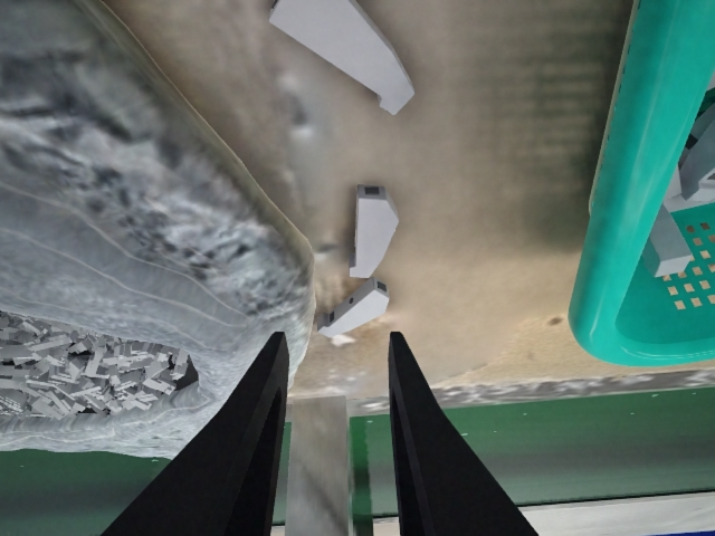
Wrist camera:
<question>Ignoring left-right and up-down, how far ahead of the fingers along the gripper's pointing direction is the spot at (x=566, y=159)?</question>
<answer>5.6 centimetres</answer>
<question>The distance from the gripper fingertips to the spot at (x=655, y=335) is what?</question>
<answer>11.1 centimetres</answer>
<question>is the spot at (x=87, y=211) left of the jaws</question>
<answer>Yep</answer>
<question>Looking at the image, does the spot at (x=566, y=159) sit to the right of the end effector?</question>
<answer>Yep</answer>
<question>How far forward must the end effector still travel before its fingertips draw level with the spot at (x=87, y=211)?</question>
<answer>1.7 centimetres</answer>
